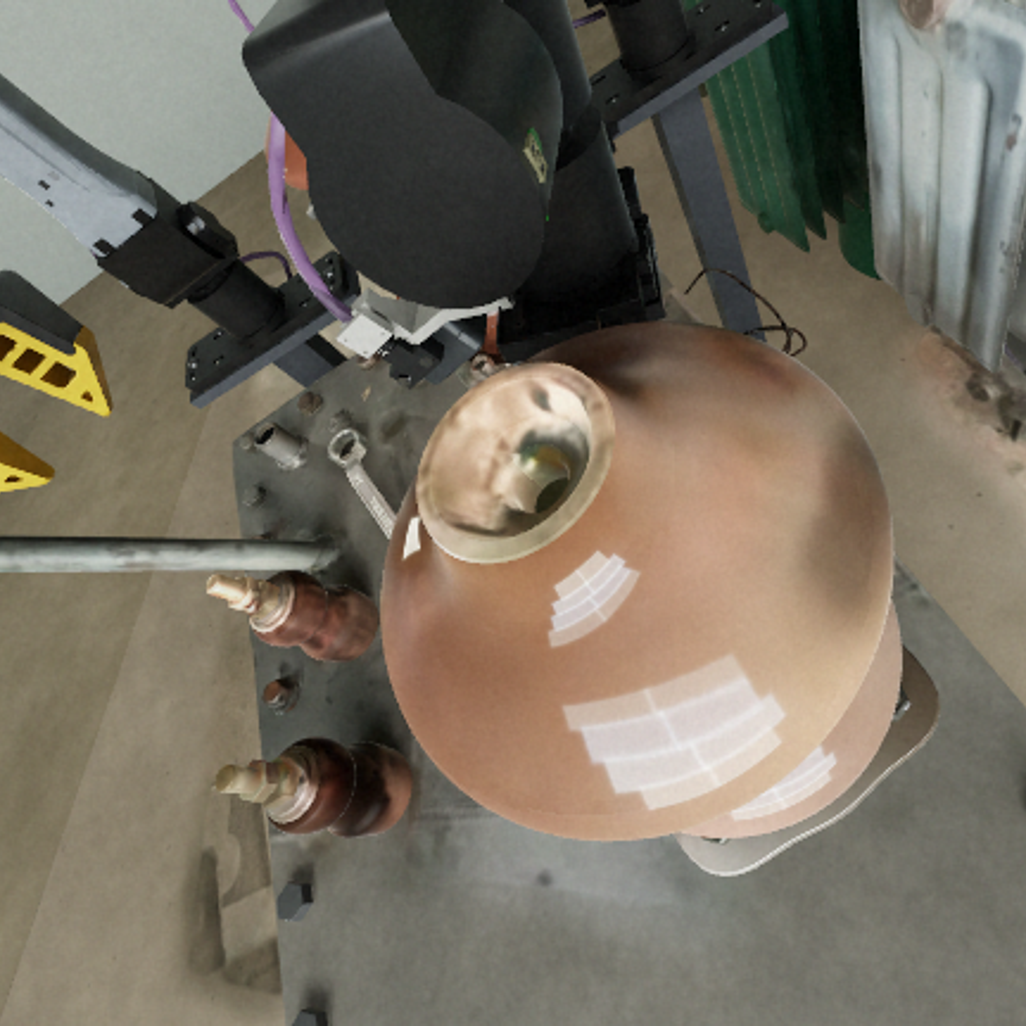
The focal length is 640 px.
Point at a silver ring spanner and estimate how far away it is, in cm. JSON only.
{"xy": [352, 469], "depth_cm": 47.8}
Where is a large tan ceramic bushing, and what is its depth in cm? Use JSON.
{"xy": [723, 649], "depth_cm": 11.5}
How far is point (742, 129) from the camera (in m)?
1.10
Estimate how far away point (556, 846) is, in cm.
32.4
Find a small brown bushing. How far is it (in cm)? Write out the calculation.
Location: (333, 775)
Opposite edges: (216, 781), (410, 791)
Span in pixels = √((410 - 216)² + (791 - 781)²) = 194 px
Real span ≈ 10.4 cm
Distance = focal length × real span / span in pixels = 640 × 10.4 / 194 = 34.3 cm
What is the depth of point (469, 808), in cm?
35.1
